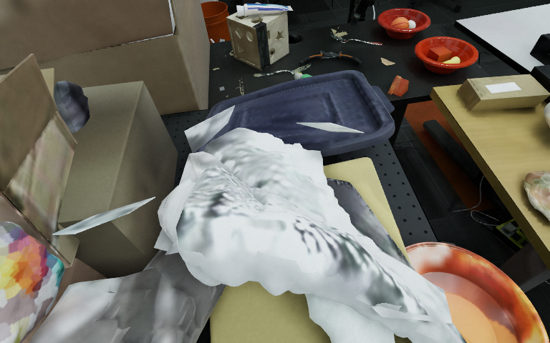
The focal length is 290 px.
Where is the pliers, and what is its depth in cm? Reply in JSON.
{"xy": [334, 54], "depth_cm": 99.1}
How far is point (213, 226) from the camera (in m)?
0.27
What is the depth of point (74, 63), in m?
0.61
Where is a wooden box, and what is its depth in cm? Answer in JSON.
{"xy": [274, 36], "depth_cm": 94.9}
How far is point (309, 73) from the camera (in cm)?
95.4
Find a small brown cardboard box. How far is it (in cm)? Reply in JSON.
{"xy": [529, 96], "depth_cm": 70.0}
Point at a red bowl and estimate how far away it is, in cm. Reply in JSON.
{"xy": [417, 16], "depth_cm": 105.9}
